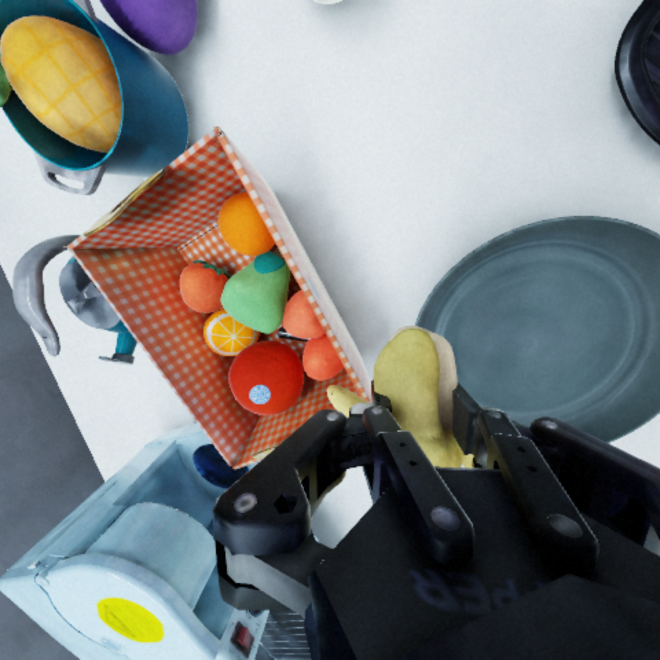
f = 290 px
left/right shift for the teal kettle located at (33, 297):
0.305m to the left.
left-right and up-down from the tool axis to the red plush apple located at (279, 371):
0.112m to the left and 0.033m down.
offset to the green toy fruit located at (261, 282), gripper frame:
0.124m to the left, 0.059m up and 0.120m forward.
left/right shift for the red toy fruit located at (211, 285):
0.179m to the left.
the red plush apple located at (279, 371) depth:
0.295m.
